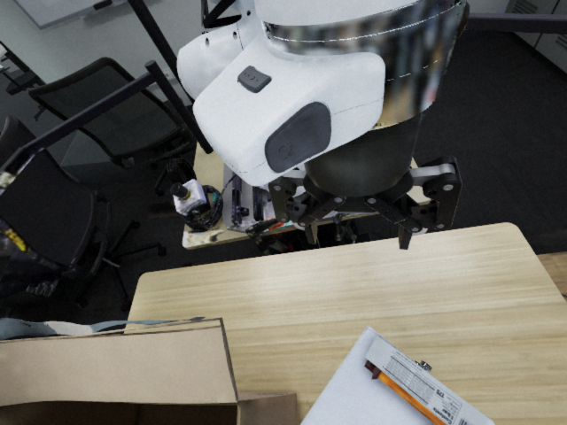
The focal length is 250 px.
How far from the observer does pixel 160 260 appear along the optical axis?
1.734 metres

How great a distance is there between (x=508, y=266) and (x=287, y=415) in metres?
0.489

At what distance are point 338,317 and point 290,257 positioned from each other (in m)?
0.174

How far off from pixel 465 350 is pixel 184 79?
2.187 ft

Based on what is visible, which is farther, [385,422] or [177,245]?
[177,245]

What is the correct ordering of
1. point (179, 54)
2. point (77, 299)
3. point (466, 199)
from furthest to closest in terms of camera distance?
point (77, 299) → point (466, 199) → point (179, 54)

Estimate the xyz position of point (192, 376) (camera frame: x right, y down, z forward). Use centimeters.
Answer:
(-8.9, 16.2, 24.8)

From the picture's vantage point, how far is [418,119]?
0.447 feet

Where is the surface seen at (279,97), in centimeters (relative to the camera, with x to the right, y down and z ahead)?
(-0.2, -4.4, 9.7)

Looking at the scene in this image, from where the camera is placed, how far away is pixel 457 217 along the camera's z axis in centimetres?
138.0

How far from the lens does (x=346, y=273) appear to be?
1.831ft

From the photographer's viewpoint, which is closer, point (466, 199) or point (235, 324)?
point (235, 324)

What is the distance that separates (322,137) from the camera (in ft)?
0.348

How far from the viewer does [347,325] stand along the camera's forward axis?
502mm

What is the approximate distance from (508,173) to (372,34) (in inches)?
73.08

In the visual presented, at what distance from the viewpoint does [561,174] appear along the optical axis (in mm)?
1361

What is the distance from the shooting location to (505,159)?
1490 mm
